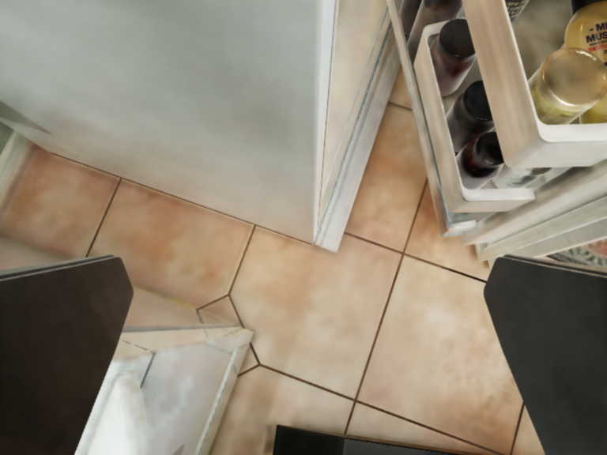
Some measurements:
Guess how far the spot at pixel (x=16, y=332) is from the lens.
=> Depth: 6.3cm.
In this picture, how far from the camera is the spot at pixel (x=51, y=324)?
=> Around 7.1cm.
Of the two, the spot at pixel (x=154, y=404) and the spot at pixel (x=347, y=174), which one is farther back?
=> Looks like the spot at pixel (x=347, y=174).
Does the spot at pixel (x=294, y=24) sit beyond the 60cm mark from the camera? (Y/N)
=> N
